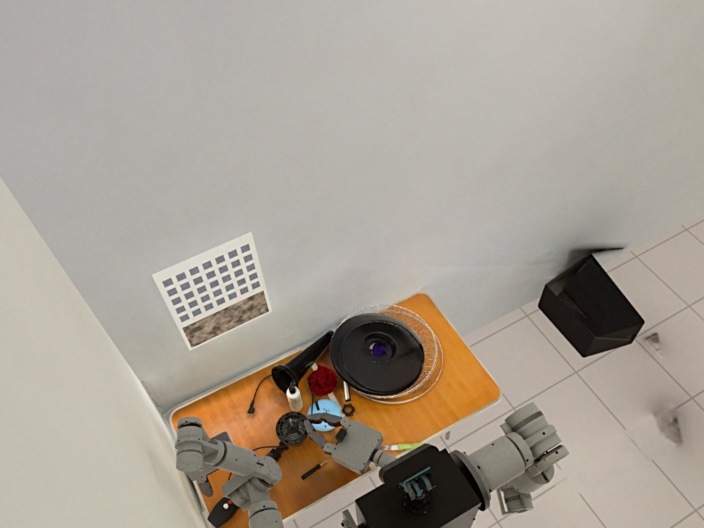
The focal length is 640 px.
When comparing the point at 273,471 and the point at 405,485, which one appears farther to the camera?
the point at 273,471

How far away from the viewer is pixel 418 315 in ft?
8.66

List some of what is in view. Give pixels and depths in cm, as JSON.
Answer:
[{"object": "red cloth", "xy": [327, 376], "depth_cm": 249.8}, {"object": "black fan motor assembly", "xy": [292, 437], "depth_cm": 233.8}, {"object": "black cone", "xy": [283, 372], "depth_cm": 254.5}]

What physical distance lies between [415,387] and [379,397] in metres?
0.14

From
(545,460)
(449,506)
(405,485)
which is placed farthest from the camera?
(545,460)

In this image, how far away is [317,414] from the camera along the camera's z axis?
2.31 meters

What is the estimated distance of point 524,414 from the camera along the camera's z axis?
1816mm

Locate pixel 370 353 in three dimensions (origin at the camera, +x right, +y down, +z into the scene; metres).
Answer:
(0.075, 0.356, 2.525)

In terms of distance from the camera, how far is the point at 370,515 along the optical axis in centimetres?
162.8

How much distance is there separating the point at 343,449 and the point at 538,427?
0.71 metres

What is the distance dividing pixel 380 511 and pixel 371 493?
4.9cm

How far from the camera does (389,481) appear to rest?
1.51m

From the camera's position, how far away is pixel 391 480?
4.977 ft

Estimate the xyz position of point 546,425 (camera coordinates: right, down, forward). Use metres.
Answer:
(0.554, 0.460, 1.809)

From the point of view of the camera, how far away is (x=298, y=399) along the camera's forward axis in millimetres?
2411

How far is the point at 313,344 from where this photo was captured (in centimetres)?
258.7

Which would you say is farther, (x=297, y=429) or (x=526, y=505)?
(x=297, y=429)

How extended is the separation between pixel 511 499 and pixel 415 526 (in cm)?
58.5
